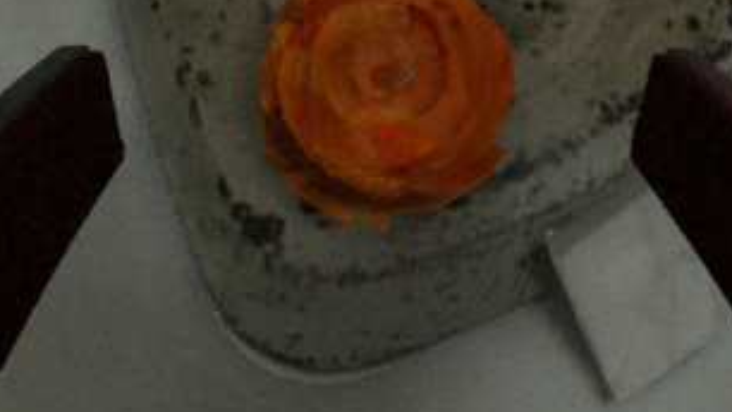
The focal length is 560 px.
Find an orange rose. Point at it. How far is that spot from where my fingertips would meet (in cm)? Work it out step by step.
Where the fingertips would meet: pixel (379, 102), depth ≈ 7.2 cm
Orange rose: pixel (333, 168), depth ≈ 11.1 cm
Forward = object depth − fingertip depth = 11.1 − 7.2 = 3.9 cm
Right of the fingertips ≈ -0.9 cm
Down from the fingertips ≈ 1.1 cm
Straight-line distance = √(forward² + right² + down²) = √(3.9² + (-0.9)² + 1.1²) = 4.2 cm
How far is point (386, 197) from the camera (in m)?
0.112
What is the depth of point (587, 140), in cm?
12.8
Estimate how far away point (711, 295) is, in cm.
13.5
